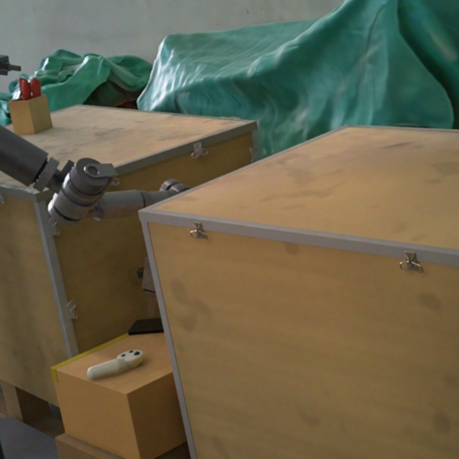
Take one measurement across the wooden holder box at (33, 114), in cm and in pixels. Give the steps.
Physical size ≈ 11.2 cm
Endpoints: (11, 119), (49, 111)
Size in the image = √((49 − 11)² + (119 − 111)²) = 39 px
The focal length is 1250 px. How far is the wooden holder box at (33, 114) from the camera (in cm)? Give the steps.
Distance from the camera = focal length × physical size / size in the image = 1250 × 11.2 / 39 = 359.0 cm
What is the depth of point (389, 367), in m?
2.208
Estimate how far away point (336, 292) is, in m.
2.247
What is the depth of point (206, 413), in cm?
265.5
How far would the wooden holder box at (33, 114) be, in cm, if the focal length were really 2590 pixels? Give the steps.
Distance from the camera = focal length × physical size / size in the image = 2590 × 11.2 / 39 = 743.8 cm
